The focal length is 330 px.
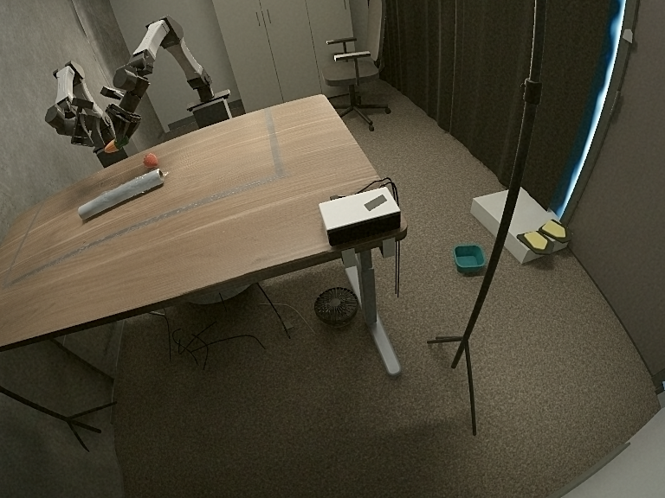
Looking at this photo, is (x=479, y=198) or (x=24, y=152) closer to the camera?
(x=24, y=152)

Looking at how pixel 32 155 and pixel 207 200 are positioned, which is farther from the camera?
pixel 32 155

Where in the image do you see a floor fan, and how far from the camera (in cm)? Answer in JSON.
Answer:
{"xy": [332, 303], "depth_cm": 148.2}

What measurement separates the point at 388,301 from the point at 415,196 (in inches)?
30.97

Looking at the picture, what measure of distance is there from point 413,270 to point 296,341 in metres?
0.692

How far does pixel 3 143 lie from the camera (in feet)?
2.948

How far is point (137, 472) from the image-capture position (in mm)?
1077

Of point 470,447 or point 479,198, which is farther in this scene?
point 479,198

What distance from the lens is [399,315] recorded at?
4.882 ft

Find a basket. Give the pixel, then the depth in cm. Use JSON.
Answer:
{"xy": [465, 253], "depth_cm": 163.5}

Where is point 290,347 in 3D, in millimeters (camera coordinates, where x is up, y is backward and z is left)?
(-457, -1456, 195)

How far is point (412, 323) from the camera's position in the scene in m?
1.448

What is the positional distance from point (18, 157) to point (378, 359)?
2.005 metres

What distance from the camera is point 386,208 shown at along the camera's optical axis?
0.573 m

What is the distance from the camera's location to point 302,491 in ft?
3.348

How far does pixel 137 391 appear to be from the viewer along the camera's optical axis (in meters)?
1.363

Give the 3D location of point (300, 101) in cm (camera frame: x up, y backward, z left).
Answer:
(51.6, -105.3, 11.3)

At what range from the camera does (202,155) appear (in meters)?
0.906

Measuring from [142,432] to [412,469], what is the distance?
4.090ft

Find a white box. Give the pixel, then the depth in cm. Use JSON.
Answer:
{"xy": [357, 210], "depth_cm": 58.0}
